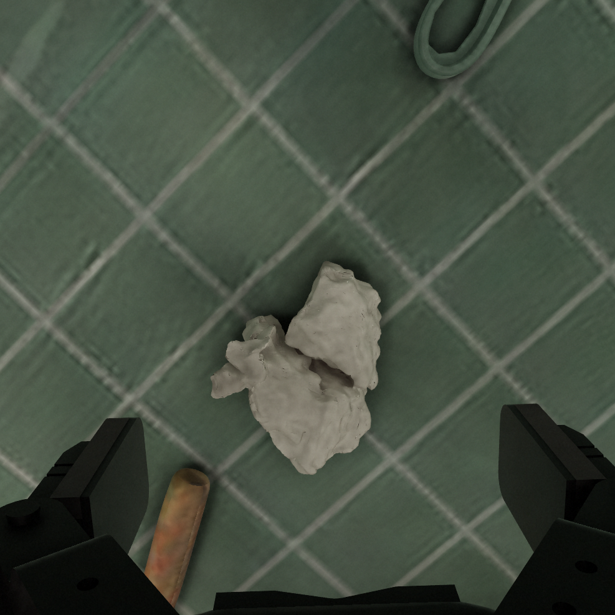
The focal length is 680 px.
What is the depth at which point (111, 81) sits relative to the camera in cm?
20.3

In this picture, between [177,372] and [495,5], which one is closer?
[495,5]

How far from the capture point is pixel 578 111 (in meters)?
0.207

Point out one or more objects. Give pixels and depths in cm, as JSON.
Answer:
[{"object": "crumpled tissue", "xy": [318, 419], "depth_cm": 19.6}, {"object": "wooden stick", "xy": [169, 574], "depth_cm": 23.0}]

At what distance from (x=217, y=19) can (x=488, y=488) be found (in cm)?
17.7

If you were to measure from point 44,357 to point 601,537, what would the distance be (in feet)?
0.605

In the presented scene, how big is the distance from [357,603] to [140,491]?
0.073 m

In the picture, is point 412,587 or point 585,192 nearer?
point 412,587

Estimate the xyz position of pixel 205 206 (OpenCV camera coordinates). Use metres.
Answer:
(-0.032, -0.032, 0.213)

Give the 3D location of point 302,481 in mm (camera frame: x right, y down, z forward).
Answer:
(-2, 61, 236)

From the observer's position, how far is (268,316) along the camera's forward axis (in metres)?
0.217

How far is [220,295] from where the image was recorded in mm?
219

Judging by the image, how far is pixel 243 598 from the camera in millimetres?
87

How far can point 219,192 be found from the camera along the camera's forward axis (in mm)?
212

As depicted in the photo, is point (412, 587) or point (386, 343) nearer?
point (412, 587)

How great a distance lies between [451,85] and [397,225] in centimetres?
4.5

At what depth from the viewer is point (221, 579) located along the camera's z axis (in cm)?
24.5

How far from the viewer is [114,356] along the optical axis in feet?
0.729
